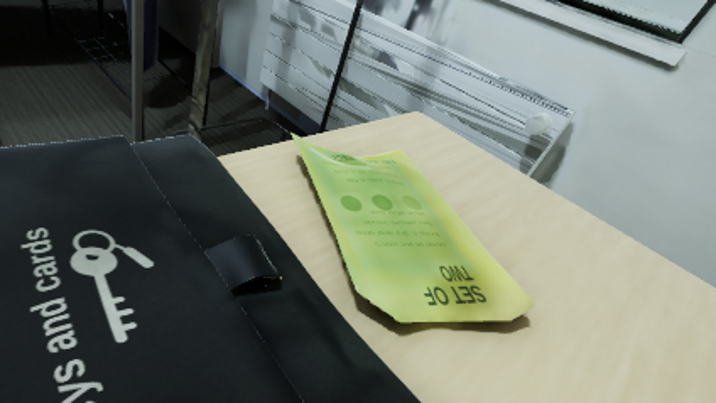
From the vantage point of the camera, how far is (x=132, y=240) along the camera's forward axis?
92 millimetres

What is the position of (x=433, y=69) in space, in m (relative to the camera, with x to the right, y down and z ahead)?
(0.215, -0.404, 1.264)

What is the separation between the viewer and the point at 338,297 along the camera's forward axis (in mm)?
121

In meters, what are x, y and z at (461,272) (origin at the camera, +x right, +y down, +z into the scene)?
(0.033, 0.024, 0.139)

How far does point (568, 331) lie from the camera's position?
0.474 ft

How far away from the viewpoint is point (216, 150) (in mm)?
1479

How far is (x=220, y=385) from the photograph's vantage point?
70 millimetres

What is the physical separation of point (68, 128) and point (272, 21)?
3.021 feet

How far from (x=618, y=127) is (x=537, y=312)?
3.756 ft

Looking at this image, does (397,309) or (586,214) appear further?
(586,214)

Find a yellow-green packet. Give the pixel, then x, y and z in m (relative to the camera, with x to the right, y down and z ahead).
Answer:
(436, 282), at (0.024, 0.027, 0.132)

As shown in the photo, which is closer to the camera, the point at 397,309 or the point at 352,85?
the point at 397,309

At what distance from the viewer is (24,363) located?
0.060 m

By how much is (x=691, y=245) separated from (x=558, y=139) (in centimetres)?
39.2

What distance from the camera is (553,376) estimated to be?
126mm

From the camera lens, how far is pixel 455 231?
15.5 cm

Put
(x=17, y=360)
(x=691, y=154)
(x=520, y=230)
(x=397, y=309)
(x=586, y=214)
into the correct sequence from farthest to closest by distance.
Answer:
(x=691, y=154)
(x=586, y=214)
(x=520, y=230)
(x=397, y=309)
(x=17, y=360)

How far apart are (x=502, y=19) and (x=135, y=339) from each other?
1.326 metres
